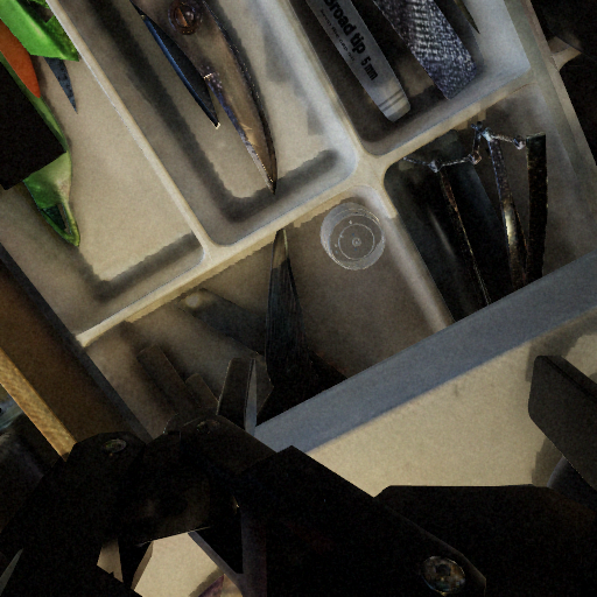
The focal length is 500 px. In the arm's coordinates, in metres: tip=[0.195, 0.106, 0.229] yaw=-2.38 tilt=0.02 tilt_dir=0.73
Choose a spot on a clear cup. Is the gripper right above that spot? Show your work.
Clear cup: at (362, 245)
Going straight down, the gripper lands at: (342, 265)
Offset right in the picture ≈ 0.007 m
Offset up in the picture ≈ 0.018 m
Picture right, in the arm's axes = (cos(yaw), sin(yaw)) = (cos(-2.38), sin(-2.38)) = (-0.724, -0.690)
Picture up, in the arm's axes = (-sin(yaw), cos(yaw)) = (0.690, -0.724)
Move = offset right × picture right + offset up × picture up = 0.007 × (-0.724, -0.690) + 0.018 × (0.690, -0.724) = (0.007, -0.018) m
New position = tip + move = (0.195, 0.106) + (0.007, -0.018) = (0.202, 0.088) m
Length of the move = √(0.007² + (-0.018)²) = 0.019 m
Lined up (within 0.02 m)? 0.019 < 0.02, so yes
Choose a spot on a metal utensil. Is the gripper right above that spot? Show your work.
Metal utensil: at (536, 162)
Going straight down, the gripper lands at: (342, 265)
Offset right in the picture ≈ 0.084 m
Offset up in the picture ≈ 0.064 m
Picture right, in the arm's axes = (cos(yaw), sin(yaw)) = (cos(-2.38), sin(-2.38)) = (-0.724, -0.690)
Picture up, in the arm's axes = (-sin(yaw), cos(yaw)) = (0.690, -0.724)
Move = offset right × picture right + offset up × picture up = 0.084 × (-0.724, -0.690) + 0.064 × (0.690, -0.724) = (-0.017, -0.104) m
New position = tip + move = (0.195, 0.106) + (-0.017, -0.104) = (0.178, 0.002) m
Length of the move = √((-0.017)² + (-0.104)²) = 0.105 m
Lined up (within 0.02 m)? 0.105 ≥ 0.02, so no
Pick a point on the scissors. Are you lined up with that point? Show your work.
Scissors: at (189, 29)
Going straight down, the gripper lands at: (342, 265)
Offset right in the picture ≈ -0.084 m
Offset up in the picture ≈ 0.127 m
Picture right, in the arm's axes = (cos(yaw), sin(yaw)) = (cos(-2.38), sin(-2.38)) = (-0.724, -0.690)
Picture up, in the arm's axes = (-sin(yaw), cos(yaw)) = (0.690, -0.724)
Move = offset right × picture right + offset up × picture up = -0.084 × (-0.724, -0.690) + 0.127 × (0.690, -0.724) = (0.148, -0.034) m
New position = tip + move = (0.195, 0.106) + (0.148, -0.034) = (0.343, 0.072) m
Length of the move = √(0.148² + (-0.034)²) = 0.152 m
Lined up (within 0.02 m)? 0.152 ≥ 0.02, so no
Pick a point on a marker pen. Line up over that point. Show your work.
Marker pen: at (366, 68)
Going straight down, the gripper lands at: (342, 265)
Offset right in the picture ≈ 0.008 m
Offset up in the picture ≈ 0.110 m
Picture right, in the arm's axes = (cos(yaw), sin(yaw)) = (cos(-2.38), sin(-2.38)) = (-0.724, -0.690)
Picture up, in the arm's axes = (-sin(yaw), cos(yaw)) = (0.690, -0.724)
Move = offset right × picture right + offset up × picture up = 0.008 × (-0.724, -0.690) + 0.110 × (0.690, -0.724) = (0.070, -0.085) m
New position = tip + move = (0.195, 0.106) + (0.070, -0.085) = (0.265, 0.021) m
Length of the move = √(0.070² + (-0.085)²) = 0.110 m
Lined up to begin with (within 0.02 m)? 0.110 ≥ 0.02, so no
